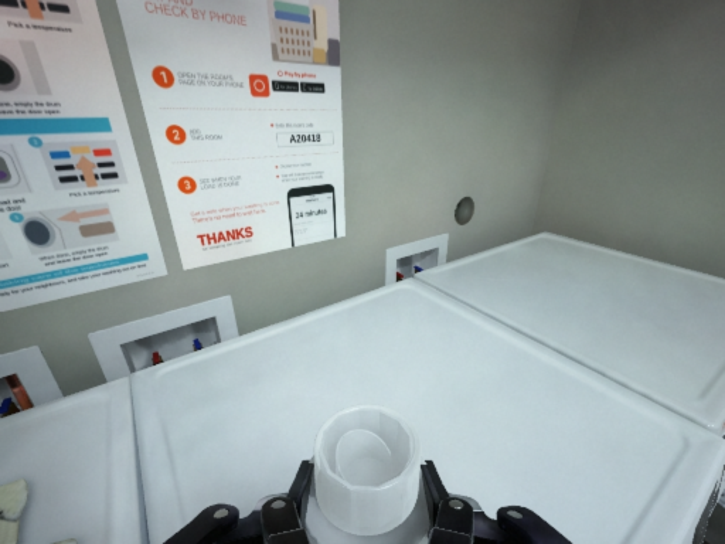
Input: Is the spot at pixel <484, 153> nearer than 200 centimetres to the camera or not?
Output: Yes
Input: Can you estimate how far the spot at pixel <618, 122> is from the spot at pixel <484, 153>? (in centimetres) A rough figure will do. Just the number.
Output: 47
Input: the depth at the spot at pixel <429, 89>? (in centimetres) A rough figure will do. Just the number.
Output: 92
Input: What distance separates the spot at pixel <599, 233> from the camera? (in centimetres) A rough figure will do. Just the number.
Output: 128
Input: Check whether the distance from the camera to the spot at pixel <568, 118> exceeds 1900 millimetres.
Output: No
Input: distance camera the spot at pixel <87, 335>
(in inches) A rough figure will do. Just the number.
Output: 26
